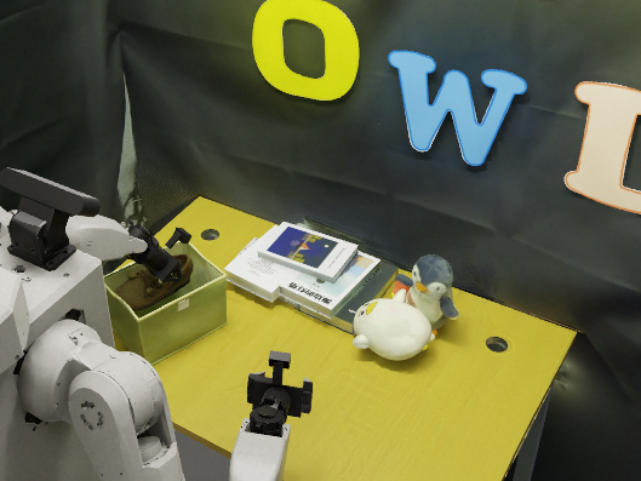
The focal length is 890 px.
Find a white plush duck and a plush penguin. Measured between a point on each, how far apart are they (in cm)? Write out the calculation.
White plush duck: pixel (384, 336), depth ≈ 215.7 cm
Plush penguin: pixel (425, 280), depth ≈ 216.6 cm
Offset across the image ≈ 16.9 cm
Depth offset = 216.6 − 215.7 = 0.9 cm
Total distance = √(offset across the image² + depth offset²) = √(16.9² + 0.9²) = 16.9 cm
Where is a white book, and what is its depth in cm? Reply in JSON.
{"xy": [267, 284], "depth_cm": 237.0}
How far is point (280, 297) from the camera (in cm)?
241.6
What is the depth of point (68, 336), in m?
1.32
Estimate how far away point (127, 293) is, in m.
2.27
